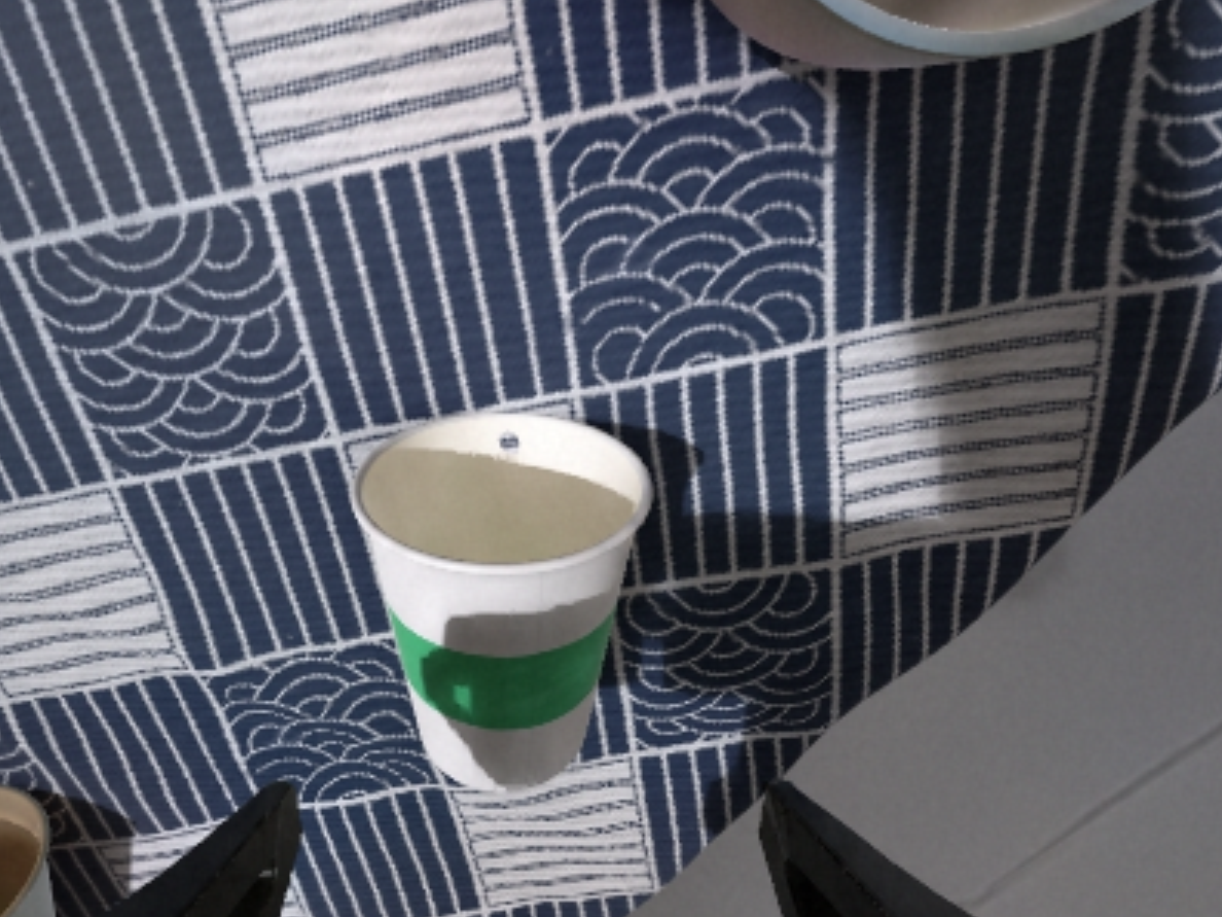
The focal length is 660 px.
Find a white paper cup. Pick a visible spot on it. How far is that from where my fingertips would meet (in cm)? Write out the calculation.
Where the fingertips would meet: at (530, 802), depth ≈ 13.1 cm
White paper cup: at (507, 686), depth ≈ 16.4 cm
Ahead = object depth - fingertip depth = 16.4 - 13.1 = 3.3 cm
Right of the fingertips ≈ -0.5 cm
Down from the fingertips ≈ -1.1 cm
Total distance = √(ahead² + right² + down²) = √(3.3² + (-0.5)² + (-1.1)²) = 3.5 cm
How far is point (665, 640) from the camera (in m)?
0.235
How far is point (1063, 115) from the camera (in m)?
0.176
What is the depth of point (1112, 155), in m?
0.178
